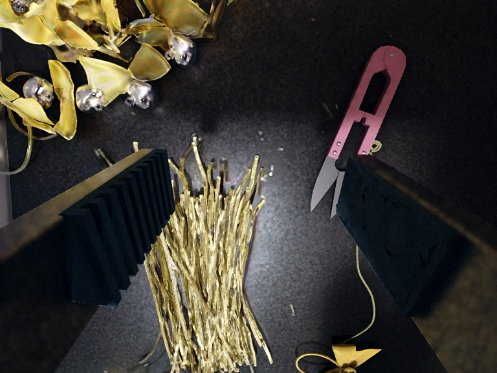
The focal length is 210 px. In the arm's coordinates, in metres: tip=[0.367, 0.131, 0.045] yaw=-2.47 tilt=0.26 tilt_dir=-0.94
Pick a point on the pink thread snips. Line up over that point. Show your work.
Pink thread snips: at (384, 54)
Spot straight below the gripper: (251, 165)
Offset right in the image ≈ 0.076 m
Offset up in the image ≈ 0.067 m
Image right, in the arm's axes = (cos(yaw), sin(yaw)) = (cos(-2.47), sin(-2.47)) = (-0.783, -0.622)
Image up, in the arm's axes = (-sin(yaw), cos(yaw)) = (0.622, -0.783)
Move = offset right × image right + offset up × image up = 0.076 × (-0.783, -0.622) + 0.067 × (0.622, -0.783) = (-0.018, -0.100) m
Target = tip + move = (0.367, 0.131) + (-0.018, -0.100) = (0.349, 0.031) m
Length of the move = √((-0.018)² + (-0.100)²) = 0.102 m
Already lined up (within 0.02 m)? 0.102 ≥ 0.02, so no
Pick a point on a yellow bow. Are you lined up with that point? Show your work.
Yellow bow: at (35, 107)
Spot straight below the gripper: (251, 165)
Offset right in the image ≈ -0.119 m
Offset up in the image ≈ 0.031 m
Image right, in the arm's axes = (cos(yaw), sin(yaw)) = (cos(-2.47), sin(-2.47)) = (-0.783, -0.622)
Image up, in the arm's axes = (-sin(yaw), cos(yaw)) = (0.622, -0.783)
Move = offset right × image right + offset up × image up = -0.119 × (-0.783, -0.622) + 0.031 × (0.622, -0.783) = (0.112, 0.050) m
Target = tip + move = (0.367, 0.131) + (0.112, 0.050) = (0.479, 0.181) m
Length of the move = √(0.112² + 0.050²) = 0.123 m
Lined up (within 0.02 m)? 0.123 ≥ 0.02, so no
